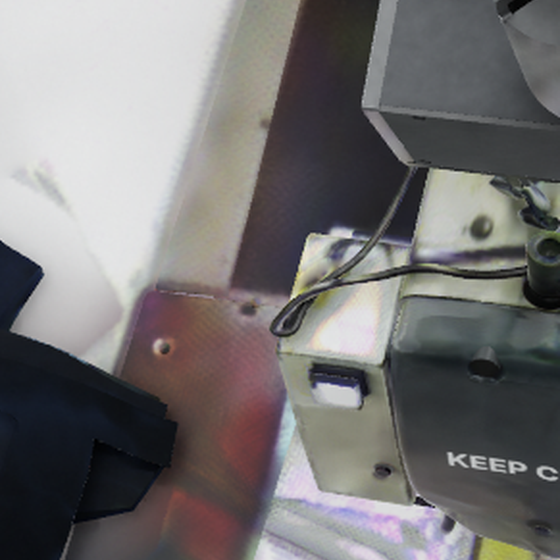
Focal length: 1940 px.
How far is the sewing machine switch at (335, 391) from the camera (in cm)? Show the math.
Actual size: about 2.3 cm
Opposite edges: (310, 388), (361, 395)
Apparent size = sqrt((361 - 310)^2 + (395 - 388)^2) = 51 px
Distance from the camera = focal length * actual size / apparent size = 1940 * 2.3 / 51 = 87.5 cm
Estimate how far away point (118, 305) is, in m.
1.25
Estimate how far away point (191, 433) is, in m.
1.19
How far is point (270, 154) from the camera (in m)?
1.28
